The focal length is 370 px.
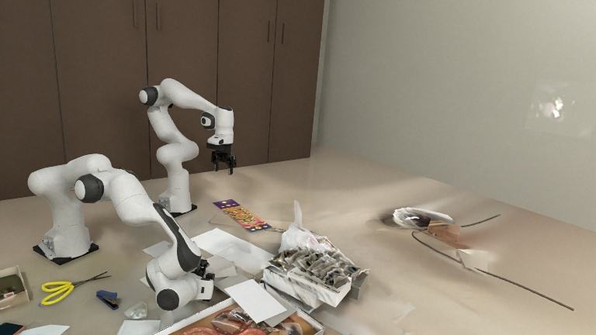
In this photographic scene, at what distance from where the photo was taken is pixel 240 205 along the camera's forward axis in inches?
89.67

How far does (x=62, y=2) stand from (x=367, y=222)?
2094mm

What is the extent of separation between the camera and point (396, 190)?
2.804 meters

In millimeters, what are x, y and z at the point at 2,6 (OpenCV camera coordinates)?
(-1485, -810, 1857)

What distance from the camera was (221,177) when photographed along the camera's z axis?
9.029ft

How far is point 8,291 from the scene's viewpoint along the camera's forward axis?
4.317 feet

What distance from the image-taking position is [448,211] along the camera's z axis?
8.113ft

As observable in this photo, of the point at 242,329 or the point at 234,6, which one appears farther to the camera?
the point at 234,6

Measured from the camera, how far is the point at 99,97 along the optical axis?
2.245 metres

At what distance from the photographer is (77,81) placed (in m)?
2.147

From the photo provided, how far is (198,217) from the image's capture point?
206.8 cm

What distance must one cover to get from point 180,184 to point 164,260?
0.928 meters

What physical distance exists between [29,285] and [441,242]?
6.217ft

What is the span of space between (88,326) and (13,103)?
1.436m

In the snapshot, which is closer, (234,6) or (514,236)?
(514,236)

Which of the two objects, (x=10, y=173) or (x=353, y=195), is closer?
(x=10, y=173)

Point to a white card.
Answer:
(260,307)

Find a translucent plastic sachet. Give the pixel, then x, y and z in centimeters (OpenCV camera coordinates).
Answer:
[140, 312], at (-54.6, 50.5, 128.2)

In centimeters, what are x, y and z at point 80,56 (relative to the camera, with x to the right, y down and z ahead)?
(-125.3, -63.6, 212.5)
